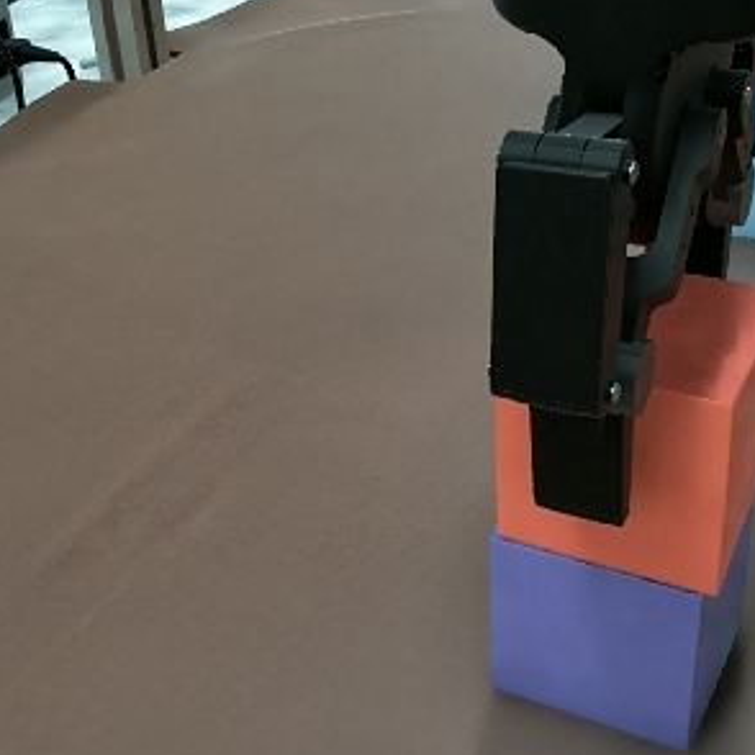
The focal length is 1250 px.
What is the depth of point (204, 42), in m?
0.968
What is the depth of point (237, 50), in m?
0.951
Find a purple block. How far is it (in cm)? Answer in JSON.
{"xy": [666, 663], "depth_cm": 34.1}
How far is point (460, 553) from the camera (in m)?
0.438
